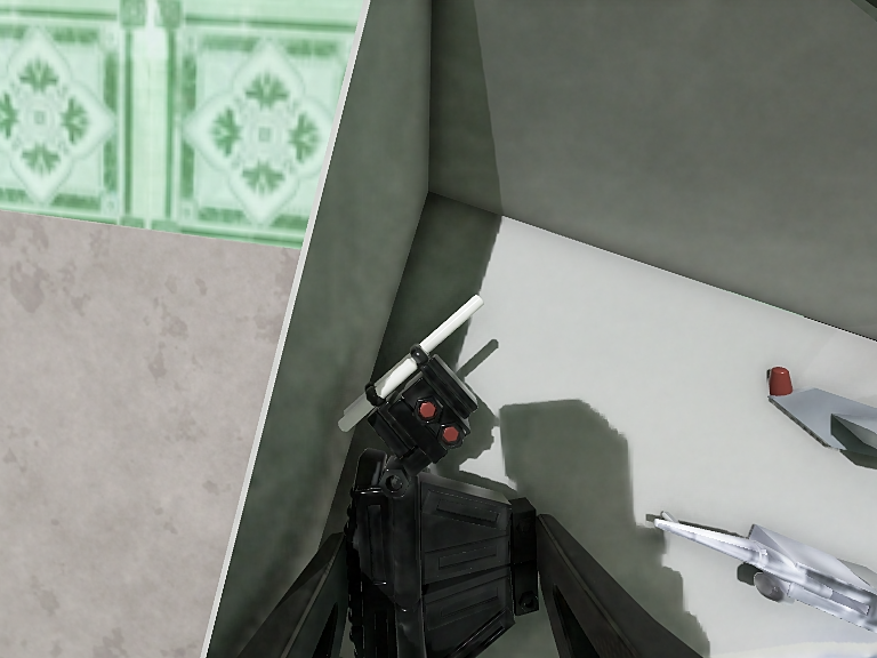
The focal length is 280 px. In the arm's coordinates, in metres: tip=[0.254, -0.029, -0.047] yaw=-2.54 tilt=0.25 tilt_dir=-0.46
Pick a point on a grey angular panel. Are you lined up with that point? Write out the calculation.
Grey angular panel: at (839, 431)
Going straight down, the gripper lands at: (447, 481)
Offset right in the picture ≈ 0.134 m
Offset up in the picture ≈ 0.022 m
Picture right, in the arm's axes = (cos(yaw), sin(yaw)) = (cos(-2.54), sin(-2.54)) = (-0.824, -0.566)
Picture up, in the arm's axes = (-sin(yaw), cos(yaw)) = (0.566, -0.824)
Move = offset right × picture right + offset up × picture up = 0.134 × (-0.824, -0.566) + 0.022 × (0.566, -0.824) = (-0.098, -0.094) m
Target = tip + move = (0.254, -0.029) + (-0.098, -0.094) = (0.156, -0.123) m
Distance to move = √((-0.098)² + (-0.094)²) = 0.136 m
Lined up (within 0.02 m)? 0.136 ≥ 0.02, so no
